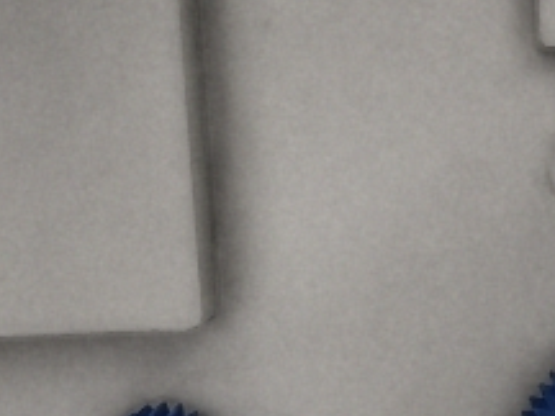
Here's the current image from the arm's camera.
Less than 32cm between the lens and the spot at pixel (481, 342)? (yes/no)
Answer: yes
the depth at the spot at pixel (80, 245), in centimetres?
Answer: The spot at pixel (80, 245) sits about 20.0cm away.
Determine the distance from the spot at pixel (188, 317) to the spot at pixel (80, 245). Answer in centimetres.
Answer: 2.4cm
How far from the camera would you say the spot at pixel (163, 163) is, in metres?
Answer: Close to 0.197m.
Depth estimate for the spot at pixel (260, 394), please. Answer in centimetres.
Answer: About 21.0cm from the camera.
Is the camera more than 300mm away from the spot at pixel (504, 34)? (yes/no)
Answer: no
